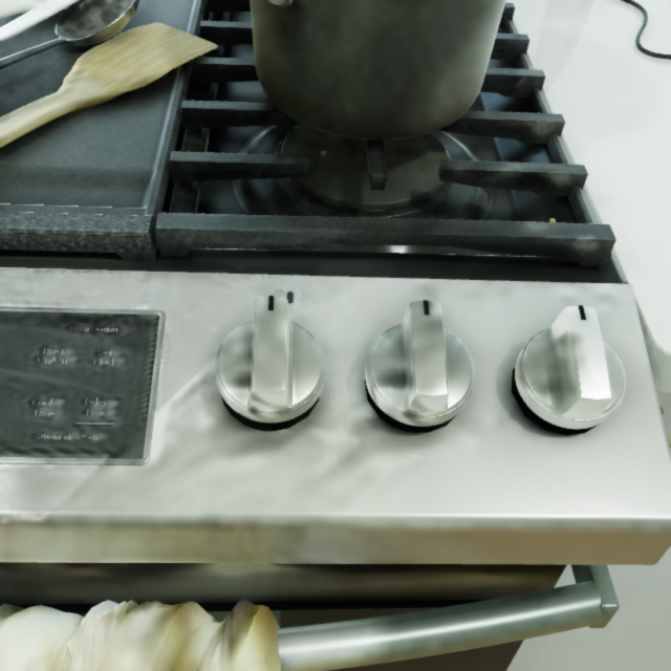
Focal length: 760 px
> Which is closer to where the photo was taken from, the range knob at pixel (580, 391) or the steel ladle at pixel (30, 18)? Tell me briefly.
Looks like the range knob.
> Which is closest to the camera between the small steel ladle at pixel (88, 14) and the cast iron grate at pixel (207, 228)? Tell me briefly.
The cast iron grate.
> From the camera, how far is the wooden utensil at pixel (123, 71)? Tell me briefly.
The camera is 51.2cm from the wooden utensil at pixel (123, 71).
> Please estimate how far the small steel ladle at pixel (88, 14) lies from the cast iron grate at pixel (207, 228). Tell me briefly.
Roughly 26.6cm.
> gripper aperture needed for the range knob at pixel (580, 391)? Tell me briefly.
Just about 5.3cm.
